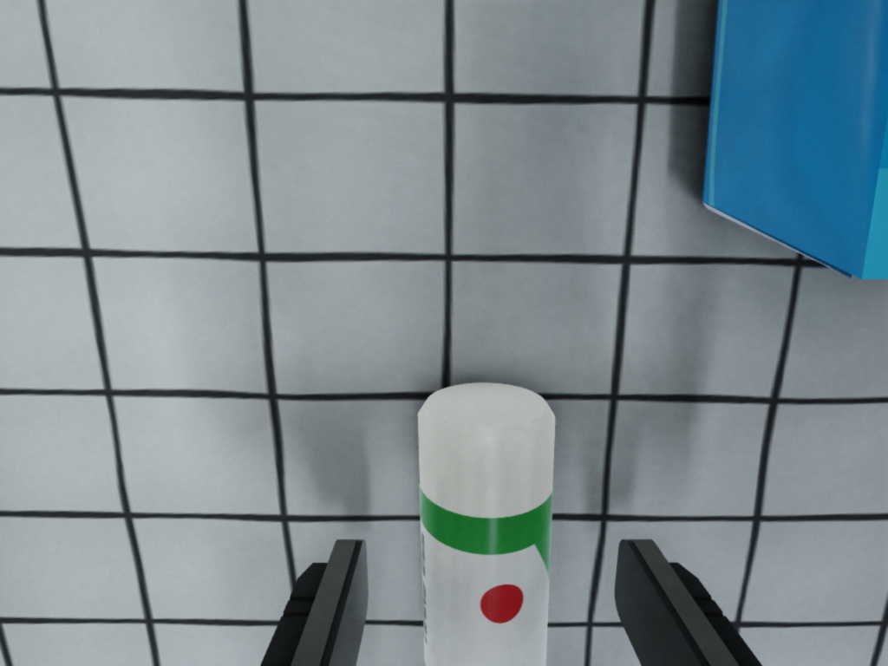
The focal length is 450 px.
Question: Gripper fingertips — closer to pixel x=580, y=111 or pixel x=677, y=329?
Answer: Pixel x=677, y=329

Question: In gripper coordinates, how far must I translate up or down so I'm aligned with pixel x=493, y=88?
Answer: Up: 11.8 centimetres

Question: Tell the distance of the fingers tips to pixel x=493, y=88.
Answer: 12.0 centimetres

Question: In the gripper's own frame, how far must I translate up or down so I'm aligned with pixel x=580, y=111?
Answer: Up: 11.3 centimetres

